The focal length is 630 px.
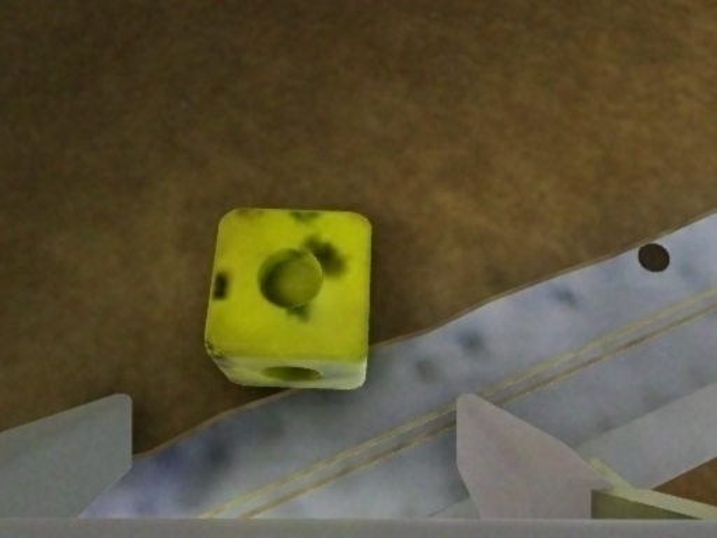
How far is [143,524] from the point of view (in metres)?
0.052

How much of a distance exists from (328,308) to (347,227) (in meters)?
0.020

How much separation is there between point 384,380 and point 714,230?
4.31 inches

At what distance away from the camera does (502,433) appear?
111mm

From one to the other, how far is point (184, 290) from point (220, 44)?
8.8 cm

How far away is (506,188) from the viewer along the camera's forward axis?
0.192m

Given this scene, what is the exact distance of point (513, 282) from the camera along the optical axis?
18.0 centimetres

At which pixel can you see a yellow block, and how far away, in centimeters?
[259,301], 13.9 centimeters

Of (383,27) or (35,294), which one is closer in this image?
(35,294)

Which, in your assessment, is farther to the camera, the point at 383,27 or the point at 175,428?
the point at 383,27

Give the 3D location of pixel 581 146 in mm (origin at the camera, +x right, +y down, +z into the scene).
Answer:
(70, -38, 198)

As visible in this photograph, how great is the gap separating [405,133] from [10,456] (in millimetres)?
141

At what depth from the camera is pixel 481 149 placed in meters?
0.197

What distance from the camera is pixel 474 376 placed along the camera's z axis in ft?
0.563

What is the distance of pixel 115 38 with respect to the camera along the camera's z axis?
0.698 feet

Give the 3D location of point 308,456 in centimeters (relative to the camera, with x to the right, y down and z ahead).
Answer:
(-1.3, 4.8, 16.3)

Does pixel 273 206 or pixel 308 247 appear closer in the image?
pixel 308 247

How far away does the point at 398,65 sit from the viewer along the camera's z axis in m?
0.209
